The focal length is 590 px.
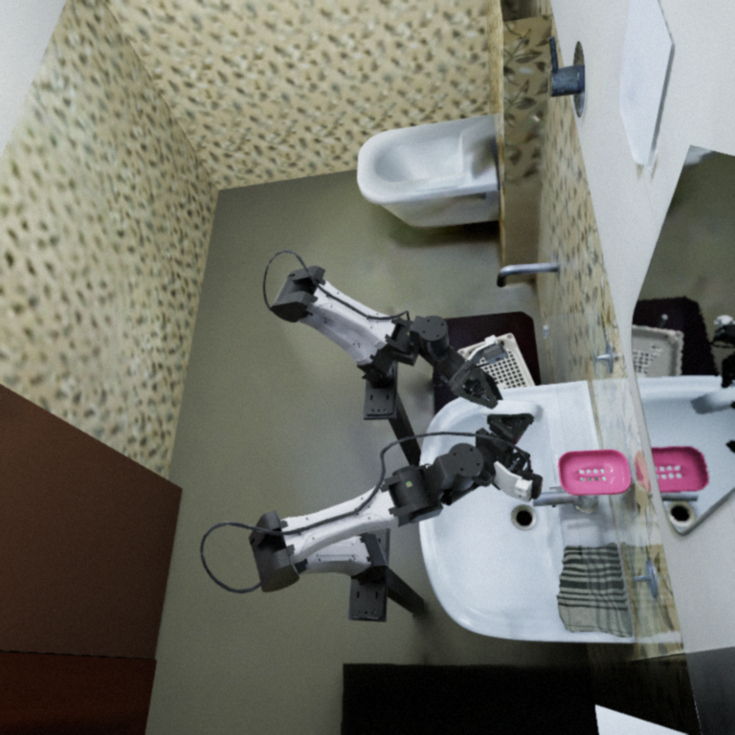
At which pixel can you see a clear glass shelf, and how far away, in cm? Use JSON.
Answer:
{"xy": [604, 525], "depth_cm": 101.2}

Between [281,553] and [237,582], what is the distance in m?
1.38

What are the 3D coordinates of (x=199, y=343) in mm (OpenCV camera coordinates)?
(-759, -110, 2681)

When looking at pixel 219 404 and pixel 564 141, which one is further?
pixel 219 404

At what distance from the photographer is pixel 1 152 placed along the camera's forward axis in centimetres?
168.5

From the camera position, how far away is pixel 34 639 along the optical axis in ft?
5.12

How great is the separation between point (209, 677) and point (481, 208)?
79.02 inches

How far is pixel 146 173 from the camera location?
2435 mm

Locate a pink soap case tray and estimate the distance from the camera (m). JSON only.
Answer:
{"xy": [574, 485], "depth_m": 1.051}

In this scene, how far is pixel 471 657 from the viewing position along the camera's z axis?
6.161ft

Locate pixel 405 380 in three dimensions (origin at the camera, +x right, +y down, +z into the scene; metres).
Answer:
(0.151, 0.052, 2.375)

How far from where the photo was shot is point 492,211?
242.7cm

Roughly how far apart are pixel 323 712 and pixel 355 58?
2.43 meters

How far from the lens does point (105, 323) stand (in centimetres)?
208.7

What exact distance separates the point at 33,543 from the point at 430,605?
121.1 cm

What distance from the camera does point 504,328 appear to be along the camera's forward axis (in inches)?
71.64

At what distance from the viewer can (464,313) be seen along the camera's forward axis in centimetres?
245.8

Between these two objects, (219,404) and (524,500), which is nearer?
(524,500)

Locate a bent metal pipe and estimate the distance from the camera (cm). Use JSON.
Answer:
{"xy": [538, 268], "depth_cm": 175.5}

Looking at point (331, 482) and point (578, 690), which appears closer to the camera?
point (578, 690)
